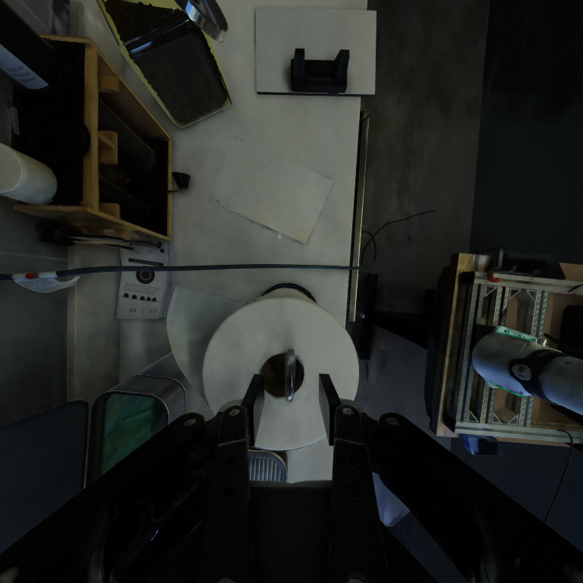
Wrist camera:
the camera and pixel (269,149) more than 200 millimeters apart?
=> yes
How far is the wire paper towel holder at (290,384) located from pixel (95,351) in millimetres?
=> 536 millimeters
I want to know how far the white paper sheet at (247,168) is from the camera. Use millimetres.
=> 469 millimeters
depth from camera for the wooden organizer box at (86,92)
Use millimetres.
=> 275 millimeters
